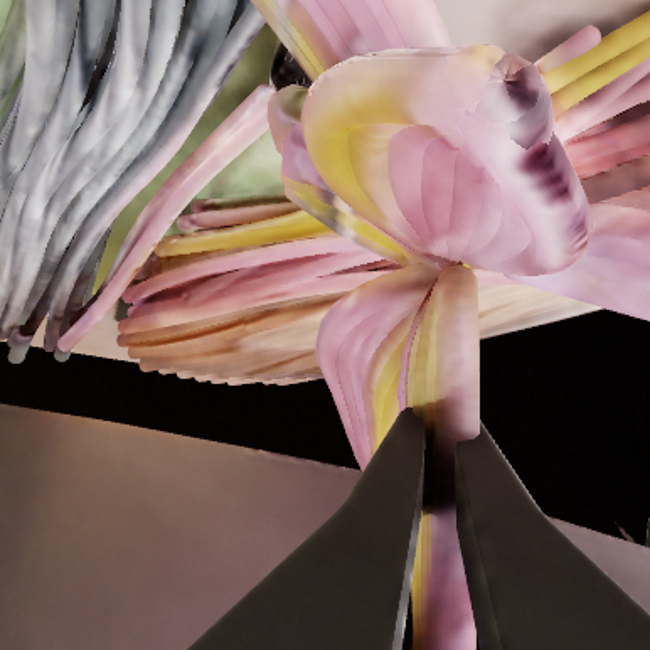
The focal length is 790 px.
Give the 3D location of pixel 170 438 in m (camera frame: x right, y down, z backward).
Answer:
(-0.050, 0.037, -0.263)

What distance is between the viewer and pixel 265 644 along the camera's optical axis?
2.33 inches

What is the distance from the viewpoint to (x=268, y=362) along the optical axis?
0.323 meters

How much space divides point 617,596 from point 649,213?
0.067 metres

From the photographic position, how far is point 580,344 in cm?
76.8

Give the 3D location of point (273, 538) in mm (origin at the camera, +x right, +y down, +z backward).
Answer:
(-15, 63, -237)

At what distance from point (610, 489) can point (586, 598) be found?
27.37 inches

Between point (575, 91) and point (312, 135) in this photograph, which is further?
point (575, 91)

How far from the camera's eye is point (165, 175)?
288 mm

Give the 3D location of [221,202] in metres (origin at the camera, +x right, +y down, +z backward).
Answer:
(-0.037, -0.045, -0.291)

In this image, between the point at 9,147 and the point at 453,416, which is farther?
the point at 9,147

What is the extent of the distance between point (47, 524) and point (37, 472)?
1.9cm

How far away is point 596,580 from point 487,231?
0.044 m

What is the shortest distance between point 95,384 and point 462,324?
0.595 meters

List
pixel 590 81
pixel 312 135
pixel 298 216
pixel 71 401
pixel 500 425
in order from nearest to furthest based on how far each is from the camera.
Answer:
pixel 312 135 < pixel 590 81 < pixel 298 216 < pixel 71 401 < pixel 500 425

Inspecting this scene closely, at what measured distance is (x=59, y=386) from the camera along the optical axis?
2.158ft

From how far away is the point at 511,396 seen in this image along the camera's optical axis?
72.7 cm

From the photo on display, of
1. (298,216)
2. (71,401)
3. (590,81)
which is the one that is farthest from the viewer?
(71,401)

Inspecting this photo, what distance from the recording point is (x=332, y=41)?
0.116 meters

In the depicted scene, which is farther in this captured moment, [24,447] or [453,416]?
[24,447]

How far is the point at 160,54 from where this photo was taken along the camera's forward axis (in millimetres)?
183

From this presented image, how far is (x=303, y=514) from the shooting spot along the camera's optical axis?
0.791 ft

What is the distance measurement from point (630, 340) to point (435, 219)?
29.32 inches
